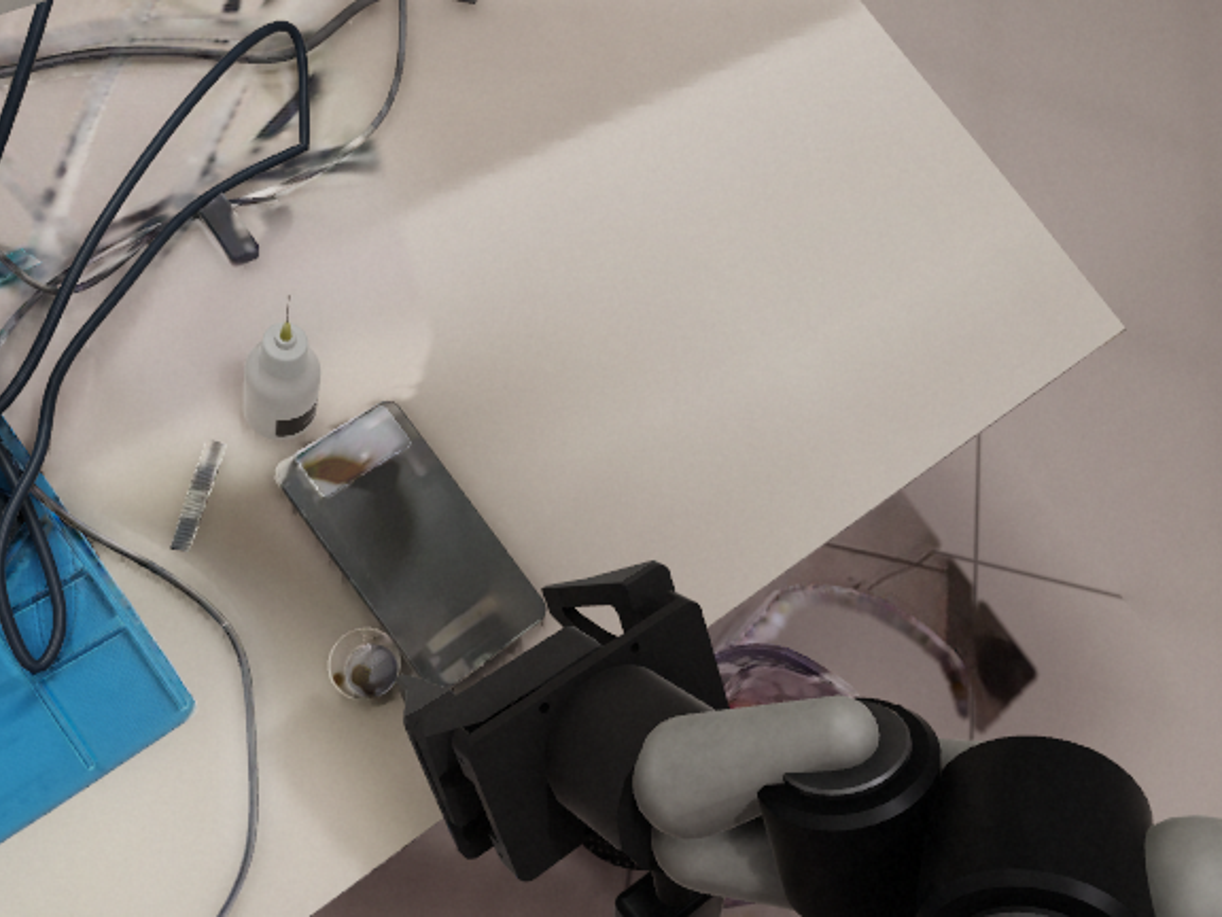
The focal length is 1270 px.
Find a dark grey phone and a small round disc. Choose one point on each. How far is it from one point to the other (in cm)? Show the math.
Dark grey phone: at (469, 593), depth ~ 64.5 cm
Small round disc: at (372, 665), depth ~ 61.3 cm
Gap in the image plane ~ 5.2 cm
Depth gap = 64.5 - 61.3 = 3.2 cm
Straight-line distance = sqrt(gap in the image plane**2 + depth gap**2) = sqrt(5.2**2 + 3.2**2) = 6.1 cm
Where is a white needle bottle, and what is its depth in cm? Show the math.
Position in the image: (274, 412)
Edges: (244, 388), (317, 397)
Span in pixels = sqrt((317 - 244)**2 + (397 - 388)**2) = 74 px
True span ~ 3.4 cm
Depth = focal length * true span / span in pixels = 1270 * 3.4 / 74 = 58.4 cm
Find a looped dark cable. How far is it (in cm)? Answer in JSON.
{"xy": [85, 56], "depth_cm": 68.9}
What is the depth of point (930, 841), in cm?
35.9
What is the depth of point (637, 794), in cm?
40.7
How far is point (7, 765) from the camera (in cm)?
55.9
